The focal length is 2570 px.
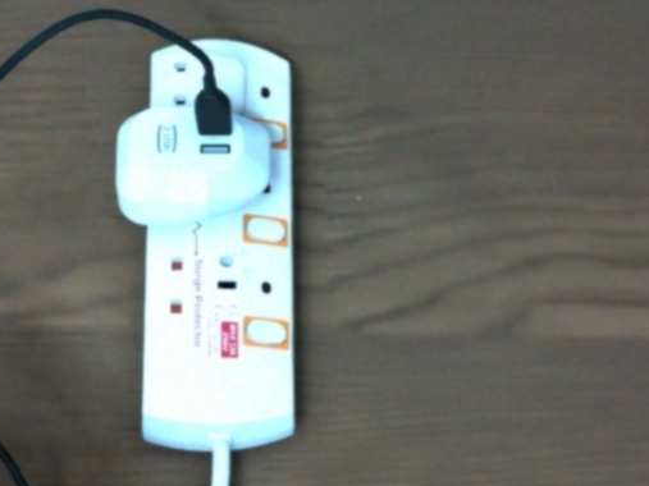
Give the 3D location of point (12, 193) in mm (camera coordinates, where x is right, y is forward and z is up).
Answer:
(-144, 1186, 23)

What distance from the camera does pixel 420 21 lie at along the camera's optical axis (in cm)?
124.6

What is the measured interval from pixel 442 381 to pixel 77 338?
16.3cm

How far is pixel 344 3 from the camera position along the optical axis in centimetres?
125.1

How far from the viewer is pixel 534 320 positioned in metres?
1.15

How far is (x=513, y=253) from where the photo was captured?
1173 millimetres

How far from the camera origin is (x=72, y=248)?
1.17 m

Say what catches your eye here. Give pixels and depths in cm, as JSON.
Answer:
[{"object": "white power strip", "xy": [197, 282], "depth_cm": 113.1}, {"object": "black charging cable", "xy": [112, 13], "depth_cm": 106.7}, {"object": "white wall charger adapter", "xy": [160, 164], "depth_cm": 112.5}, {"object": "white cord", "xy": [219, 453], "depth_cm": 109.5}, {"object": "black charger plug", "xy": [213, 111], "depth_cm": 111.8}]

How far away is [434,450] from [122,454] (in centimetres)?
13.5

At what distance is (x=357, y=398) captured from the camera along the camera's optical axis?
113.0cm

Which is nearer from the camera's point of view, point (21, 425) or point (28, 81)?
point (21, 425)

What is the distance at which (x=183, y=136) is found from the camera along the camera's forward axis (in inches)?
44.62

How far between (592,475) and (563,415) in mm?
32

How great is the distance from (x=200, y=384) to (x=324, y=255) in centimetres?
10.3

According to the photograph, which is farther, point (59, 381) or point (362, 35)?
point (362, 35)

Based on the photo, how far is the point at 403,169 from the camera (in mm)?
1198

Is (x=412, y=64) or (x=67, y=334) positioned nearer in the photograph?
(x=67, y=334)

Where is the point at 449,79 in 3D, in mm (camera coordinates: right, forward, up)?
(60, 1227, 78)
